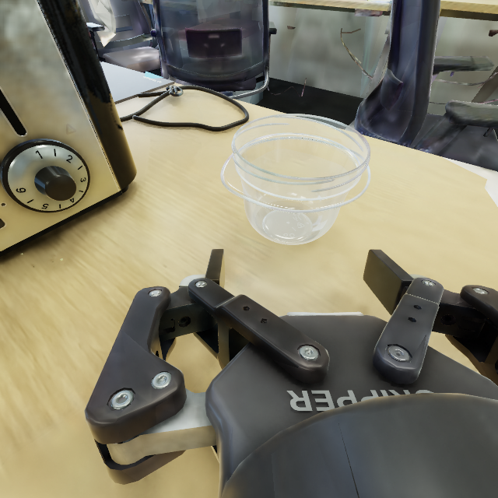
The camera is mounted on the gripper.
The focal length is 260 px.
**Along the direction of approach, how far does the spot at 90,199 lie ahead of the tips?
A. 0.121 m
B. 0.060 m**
B

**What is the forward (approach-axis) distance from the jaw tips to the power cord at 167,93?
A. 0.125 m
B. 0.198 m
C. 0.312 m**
C

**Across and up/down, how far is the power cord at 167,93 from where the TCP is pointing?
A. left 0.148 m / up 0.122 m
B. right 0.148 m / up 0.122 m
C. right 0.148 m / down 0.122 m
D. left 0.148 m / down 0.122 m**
A

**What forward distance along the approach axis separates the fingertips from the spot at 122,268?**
0.015 m.

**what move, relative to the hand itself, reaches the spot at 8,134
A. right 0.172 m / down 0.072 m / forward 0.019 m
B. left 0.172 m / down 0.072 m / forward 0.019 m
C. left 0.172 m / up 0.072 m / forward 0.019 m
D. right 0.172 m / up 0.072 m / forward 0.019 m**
C

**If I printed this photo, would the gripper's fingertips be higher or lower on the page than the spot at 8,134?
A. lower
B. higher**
A

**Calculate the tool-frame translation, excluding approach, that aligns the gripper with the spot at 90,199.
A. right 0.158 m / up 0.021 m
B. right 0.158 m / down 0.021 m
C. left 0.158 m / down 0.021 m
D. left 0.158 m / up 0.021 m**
D

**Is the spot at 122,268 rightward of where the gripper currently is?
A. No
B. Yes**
A

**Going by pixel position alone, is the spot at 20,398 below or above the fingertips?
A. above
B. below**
B

